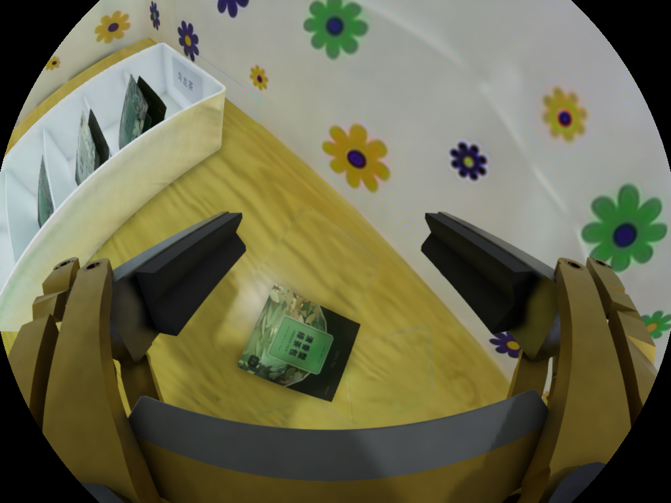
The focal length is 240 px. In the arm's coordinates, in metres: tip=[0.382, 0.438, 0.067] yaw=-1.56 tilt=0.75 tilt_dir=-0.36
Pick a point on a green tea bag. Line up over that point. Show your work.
Green tea bag: pixel (296, 337)
Spot straight below the gripper: (299, 264)
Offset right in the picture ≈ -0.002 m
Offset up in the picture ≈ -0.065 m
Picture right, in the arm's axes = (cos(yaw), sin(yaw)) = (cos(-1.56), sin(-1.56)) = (0.011, -1.000)
Picture up, in the arm's axes = (-sin(yaw), cos(yaw)) = (1.000, 0.011)
Move = offset right × picture right + offset up × picture up = -0.002 × (0.011, -1.000) + (-0.065) × (1.000, 0.011) = (-0.065, 0.001) m
Target = tip + move = (0.382, 0.438) + (-0.065, 0.001) = (0.317, 0.439) m
Length of the move = √((-0.065)² + 0.001²) = 0.065 m
Lined up already (within 0.02 m)? 0.065 ≥ 0.02, so no
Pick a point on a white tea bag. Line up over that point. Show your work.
White tea bag: pixel (88, 152)
Spot straight below the gripper: (299, 264)
Offset right in the picture ≈ -0.209 m
Offset up in the picture ≈ 0.059 m
Picture right, in the arm's axes = (cos(yaw), sin(yaw)) = (cos(-1.56), sin(-1.56)) = (0.011, -1.000)
Picture up, in the arm's axes = (-sin(yaw), cos(yaw)) = (1.000, 0.011)
Move = offset right × picture right + offset up × picture up = -0.209 × (0.011, -1.000) + 0.059 × (1.000, 0.011) = (0.057, 0.210) m
Target = tip + move = (0.382, 0.438) + (0.057, 0.210) = (0.439, 0.648) m
Length of the move = √(0.057² + 0.210²) = 0.218 m
Lined up already (within 0.02 m)? 0.218 ≥ 0.02, so no
